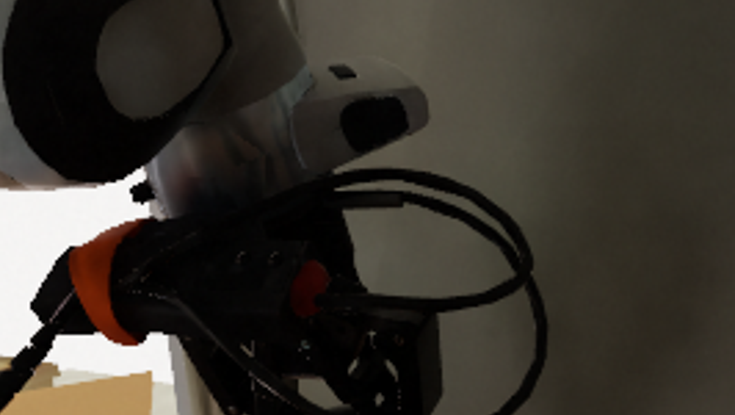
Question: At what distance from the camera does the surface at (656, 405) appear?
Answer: 69.6 cm

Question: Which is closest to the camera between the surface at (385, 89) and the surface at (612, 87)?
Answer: the surface at (385, 89)

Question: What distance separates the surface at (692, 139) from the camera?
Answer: 65.6 cm

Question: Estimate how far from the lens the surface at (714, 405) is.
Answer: 67.2 cm

